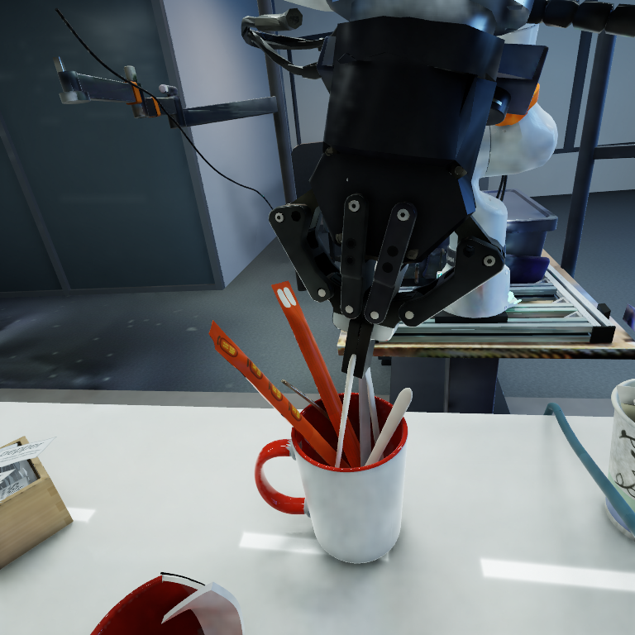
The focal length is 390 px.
farther from lens, the orange packet near (279, 289) or the plastic knife near (346, 401): The orange packet
Euclidean the orange packet near (279, 289)–the blue cable near (596, 475): 27.7 centimetres
pixel (366, 193) depth: 19.8 centimetres
the blue cable near (596, 475) depth (from camera): 28.4 centimetres
